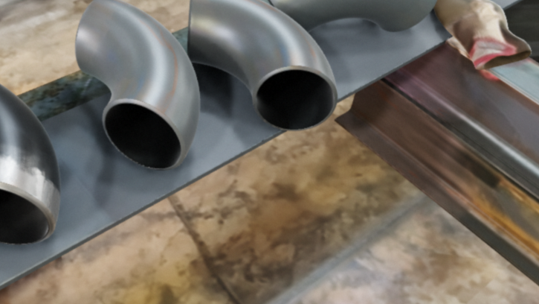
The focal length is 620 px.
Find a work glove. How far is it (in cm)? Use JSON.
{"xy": [456, 9], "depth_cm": 102.2}
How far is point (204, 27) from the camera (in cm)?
83.4
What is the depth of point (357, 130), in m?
1.303
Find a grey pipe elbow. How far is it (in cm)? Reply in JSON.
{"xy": [110, 48], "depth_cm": 77.6}
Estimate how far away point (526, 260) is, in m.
1.124
